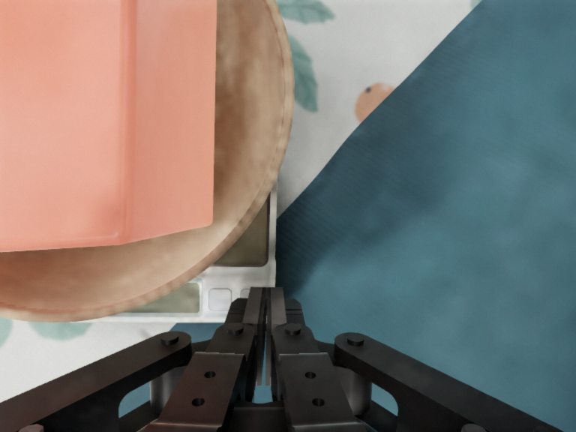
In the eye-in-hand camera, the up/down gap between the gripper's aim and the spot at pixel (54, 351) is 23 millimeters down.
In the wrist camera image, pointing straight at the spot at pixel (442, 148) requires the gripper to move up.
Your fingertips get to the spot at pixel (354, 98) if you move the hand 42 millimeters right, 92 millimeters up and 37 millimeters forward.
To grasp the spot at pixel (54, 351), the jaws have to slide left.
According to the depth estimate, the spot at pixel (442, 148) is 175 millimeters from the camera.
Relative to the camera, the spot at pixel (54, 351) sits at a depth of 164 millimeters.
